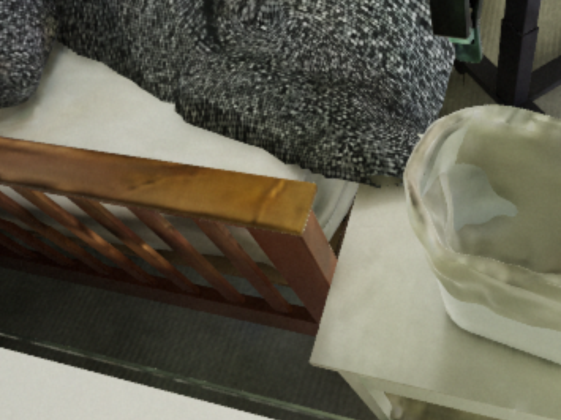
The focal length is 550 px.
Estimate the camera's range to point [271, 390].
Options: 1.445 m | 0.864 m | 2.418 m | 0.516 m
=> 1.445 m
If I drew a straight line from the lined bin seen at [525, 210] to point [271, 390], how long would it be?
Options: 6.041 m | 0.974 m | 1.790 m | 3.288 m
=> 0.974 m
Please give distance of point [448, 105] from point [46, 84].
Options: 7.629 m | 4.040 m | 2.140 m | 1.133 m
=> 1.133 m
